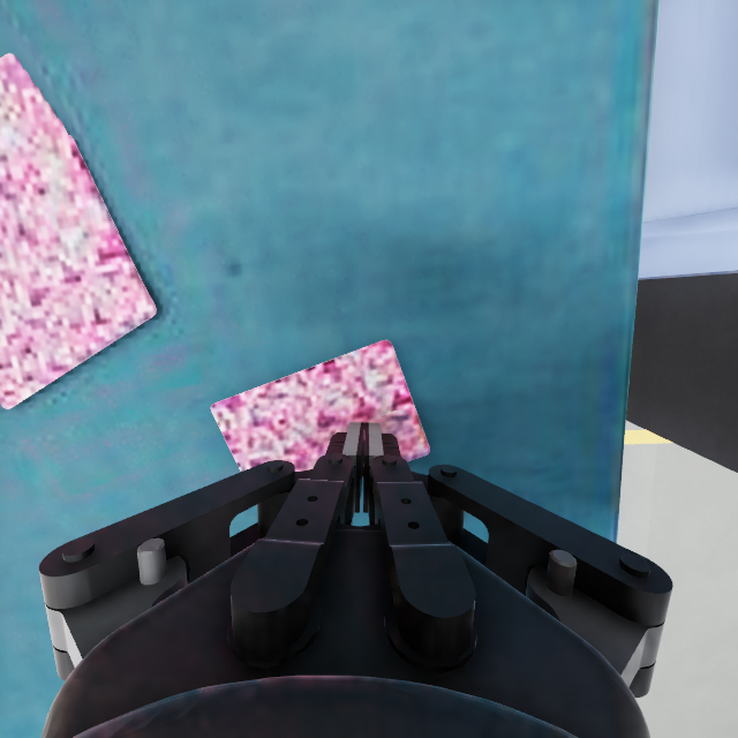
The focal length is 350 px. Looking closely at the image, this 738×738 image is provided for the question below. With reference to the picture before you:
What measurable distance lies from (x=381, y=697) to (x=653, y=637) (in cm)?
7.3

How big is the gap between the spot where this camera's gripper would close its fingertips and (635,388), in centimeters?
32.2

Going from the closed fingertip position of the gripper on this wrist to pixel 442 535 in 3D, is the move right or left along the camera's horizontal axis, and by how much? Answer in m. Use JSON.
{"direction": "right", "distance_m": 0.017}

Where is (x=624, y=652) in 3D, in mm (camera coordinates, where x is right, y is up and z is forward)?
(45, -49, 60)

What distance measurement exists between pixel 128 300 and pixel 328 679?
162mm

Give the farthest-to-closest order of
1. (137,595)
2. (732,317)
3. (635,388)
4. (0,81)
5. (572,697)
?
(635,388) → (732,317) → (0,81) → (137,595) → (572,697)

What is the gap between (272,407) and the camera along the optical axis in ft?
0.508

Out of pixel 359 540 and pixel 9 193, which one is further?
pixel 9 193

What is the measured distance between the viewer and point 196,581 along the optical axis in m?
0.066

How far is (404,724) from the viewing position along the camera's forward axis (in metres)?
0.022

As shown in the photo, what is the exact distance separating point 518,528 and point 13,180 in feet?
0.710

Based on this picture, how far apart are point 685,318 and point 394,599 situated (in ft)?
1.120

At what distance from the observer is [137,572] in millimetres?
73

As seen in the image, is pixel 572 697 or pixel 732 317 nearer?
pixel 572 697

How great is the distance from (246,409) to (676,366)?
34.1 cm

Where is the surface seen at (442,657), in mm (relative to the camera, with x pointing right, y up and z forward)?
(11, -42, 50)

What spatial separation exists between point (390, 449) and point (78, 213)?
15.6cm

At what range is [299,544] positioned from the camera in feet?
0.207

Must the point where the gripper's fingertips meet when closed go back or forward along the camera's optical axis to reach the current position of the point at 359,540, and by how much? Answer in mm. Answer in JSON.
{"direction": "back", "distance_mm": 74}

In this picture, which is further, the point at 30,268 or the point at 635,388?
the point at 635,388

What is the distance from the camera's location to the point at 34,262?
14.2 centimetres

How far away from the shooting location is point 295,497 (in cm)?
8.2

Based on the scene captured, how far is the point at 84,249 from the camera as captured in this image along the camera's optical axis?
0.141 m

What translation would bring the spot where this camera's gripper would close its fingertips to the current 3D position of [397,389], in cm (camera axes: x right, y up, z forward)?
(1.5, 2.6, 0.2)

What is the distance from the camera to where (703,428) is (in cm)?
27.0

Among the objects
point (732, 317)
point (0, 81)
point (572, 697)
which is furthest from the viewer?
point (732, 317)

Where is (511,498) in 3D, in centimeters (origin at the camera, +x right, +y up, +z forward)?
(3.9, -3.5, 9.3)
